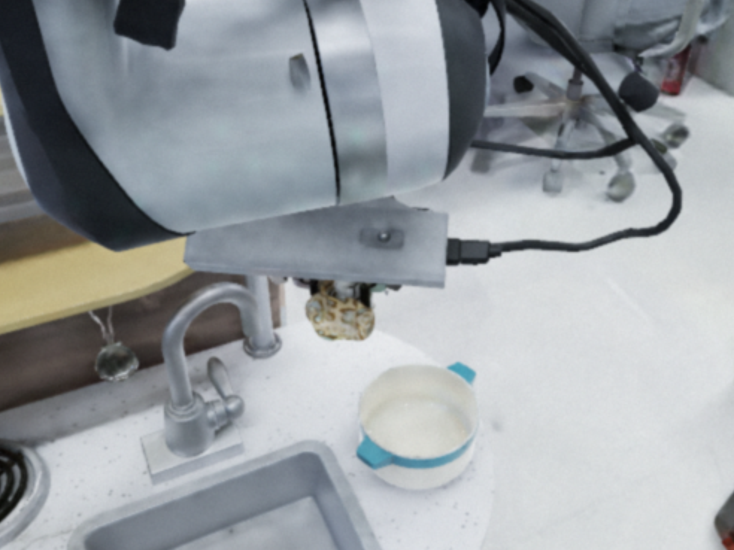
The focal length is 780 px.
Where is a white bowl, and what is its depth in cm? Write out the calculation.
Position in the image: (409, 418)
Endpoints: (418, 364), (418, 488)
Size in the image = 488 - 364 = 124 px
Actual size ≈ 13.2 cm
Depth = focal length × actual size / size in the image = 780 × 13.2 / 124 = 83.0 cm
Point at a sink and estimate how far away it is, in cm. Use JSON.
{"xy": [291, 534], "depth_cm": 80.2}
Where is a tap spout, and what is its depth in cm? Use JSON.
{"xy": [175, 353], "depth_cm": 70.0}
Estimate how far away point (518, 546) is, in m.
1.364
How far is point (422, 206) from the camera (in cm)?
216.2
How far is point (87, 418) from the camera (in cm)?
81.6
